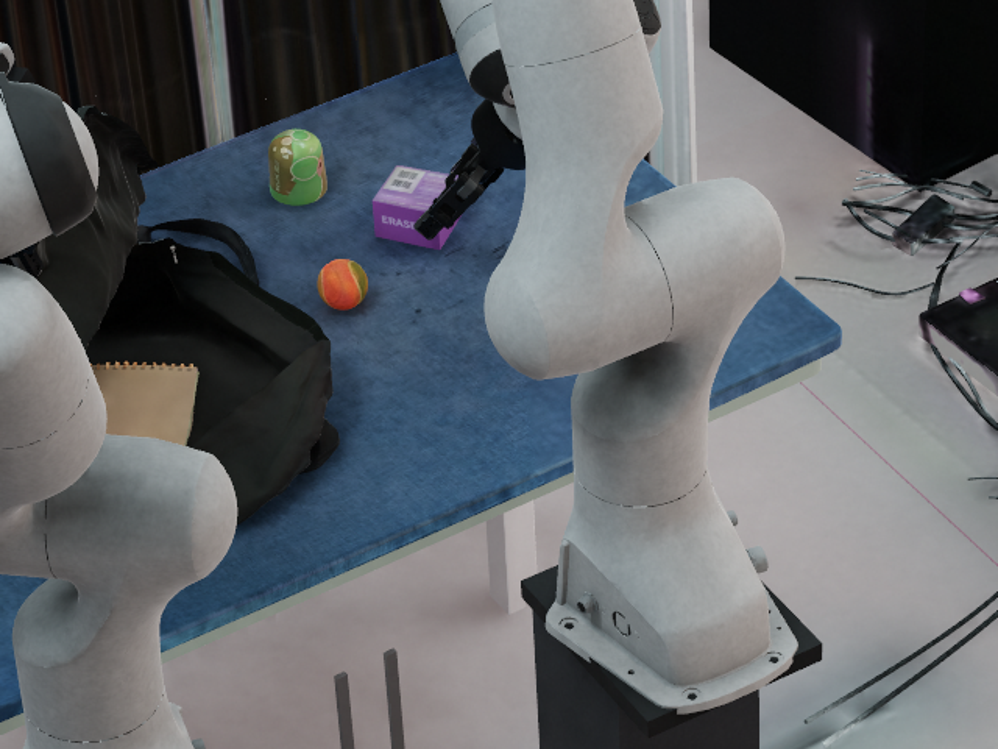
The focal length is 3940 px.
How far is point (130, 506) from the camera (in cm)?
286.8
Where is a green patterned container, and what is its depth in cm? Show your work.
Location: (292, 184)
Opposite edges: (269, 183), (325, 178)
Size in pixels = √((325 - 269)² + (183 - 178)²) = 56 px
Physical size ≈ 5.4 cm
Distance from the camera = focal length · physical size / size in pixels = 3940 · 5.4 / 56 = 379.9 cm
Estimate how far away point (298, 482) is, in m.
3.468
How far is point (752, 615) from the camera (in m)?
3.218
